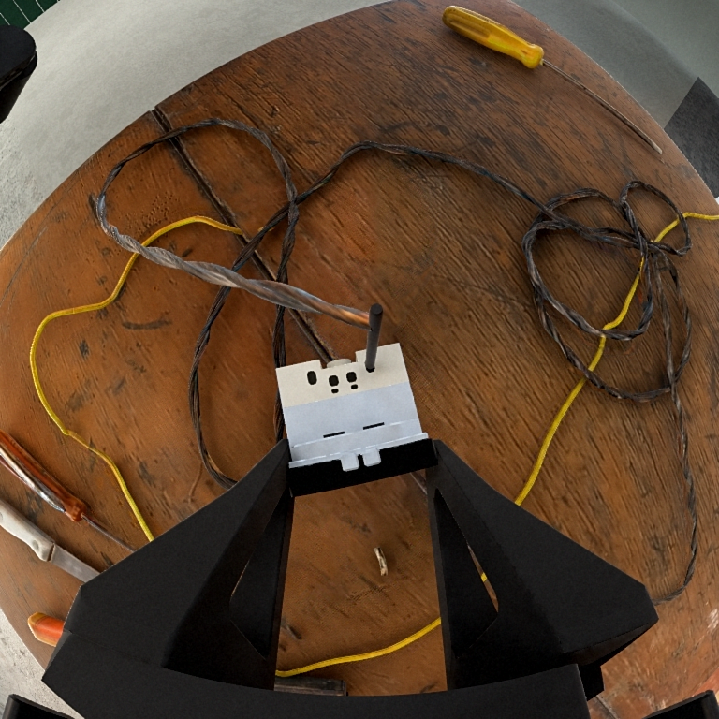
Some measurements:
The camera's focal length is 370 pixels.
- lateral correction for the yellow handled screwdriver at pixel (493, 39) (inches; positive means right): 3.9
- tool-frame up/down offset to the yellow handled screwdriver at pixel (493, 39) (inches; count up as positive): 7.6
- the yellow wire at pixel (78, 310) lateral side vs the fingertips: left
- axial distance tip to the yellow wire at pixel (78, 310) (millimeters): 61
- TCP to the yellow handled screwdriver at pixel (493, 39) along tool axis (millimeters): 195
